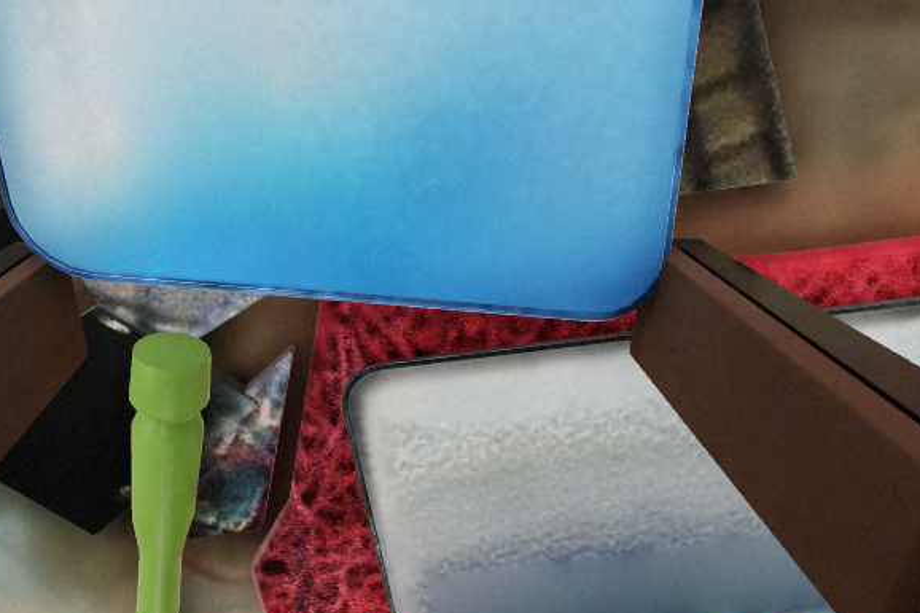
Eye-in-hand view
- depth at the green screwdriver: 4.9 inches
- the green screwdriver horizontal offset from tool tip: left by 1.5 inches
